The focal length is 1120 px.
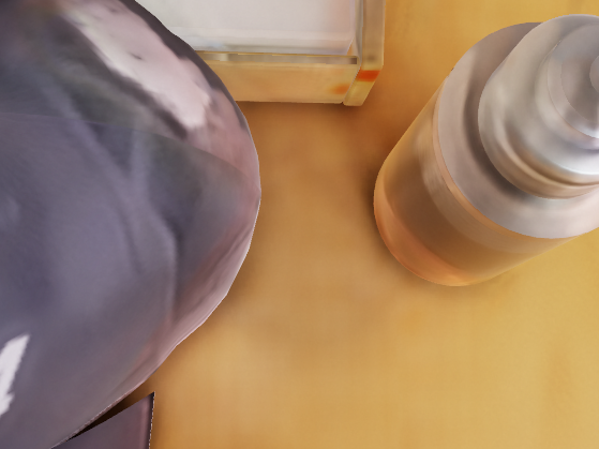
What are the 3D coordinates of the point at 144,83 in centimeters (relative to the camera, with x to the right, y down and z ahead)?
(-4.9, -4.5, 36.5)

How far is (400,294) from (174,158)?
12.6 cm

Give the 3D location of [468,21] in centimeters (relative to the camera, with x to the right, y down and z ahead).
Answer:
(7.2, -8.5, 47.5)

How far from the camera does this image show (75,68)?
35.6 cm

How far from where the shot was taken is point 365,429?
44.1 centimetres

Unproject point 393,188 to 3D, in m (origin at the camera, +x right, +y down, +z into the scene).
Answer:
(0.034, -0.013, 0.409)

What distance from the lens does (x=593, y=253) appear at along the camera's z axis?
462 millimetres

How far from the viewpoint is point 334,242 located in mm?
453

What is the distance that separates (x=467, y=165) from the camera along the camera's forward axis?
33.2 centimetres

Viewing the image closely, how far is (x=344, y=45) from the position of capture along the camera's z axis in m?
0.413

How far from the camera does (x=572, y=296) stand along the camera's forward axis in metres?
0.458

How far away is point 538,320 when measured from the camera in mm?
455

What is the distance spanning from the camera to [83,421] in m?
0.405
